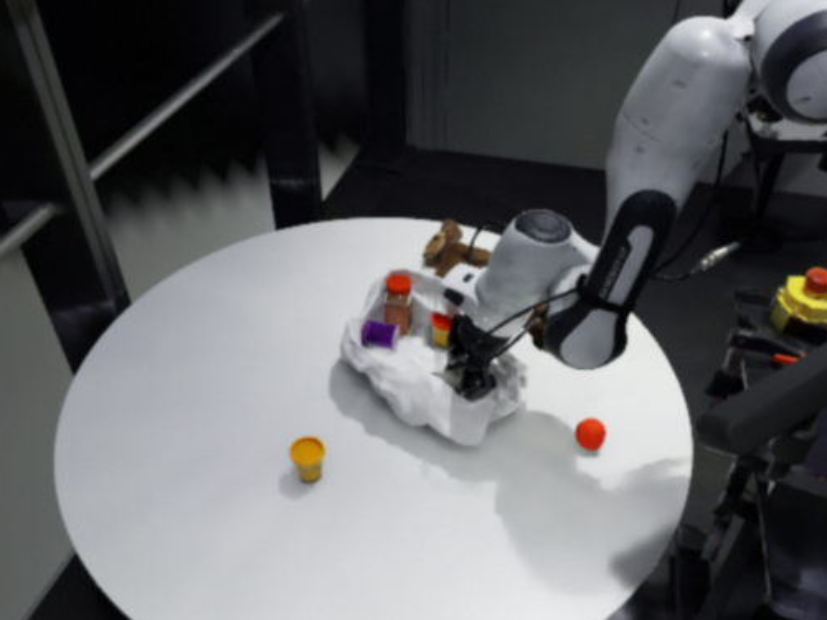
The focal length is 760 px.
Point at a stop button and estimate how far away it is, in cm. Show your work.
Pixel: (796, 299)
Edge pixels: (794, 337), (825, 269)
Apparent size = √((825 − 794)² + (337 − 269)²) = 75 px
Physical size ≈ 11.2 cm
Distance from the camera = focal length × physical size / apparent size = 760 × 11.2 / 75 = 113.5 cm
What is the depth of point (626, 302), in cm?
88.7
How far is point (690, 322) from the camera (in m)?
2.407
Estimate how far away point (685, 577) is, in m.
1.613
